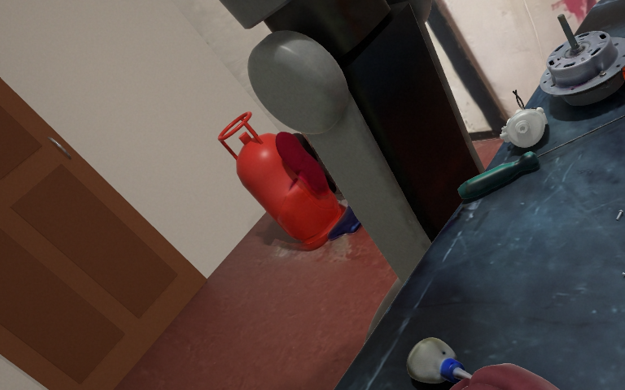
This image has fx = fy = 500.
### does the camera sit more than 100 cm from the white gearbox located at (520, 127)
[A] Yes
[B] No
B

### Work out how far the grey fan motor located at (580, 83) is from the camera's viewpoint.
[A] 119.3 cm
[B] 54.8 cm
B

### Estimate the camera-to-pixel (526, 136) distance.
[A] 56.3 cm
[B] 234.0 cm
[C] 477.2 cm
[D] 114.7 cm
A

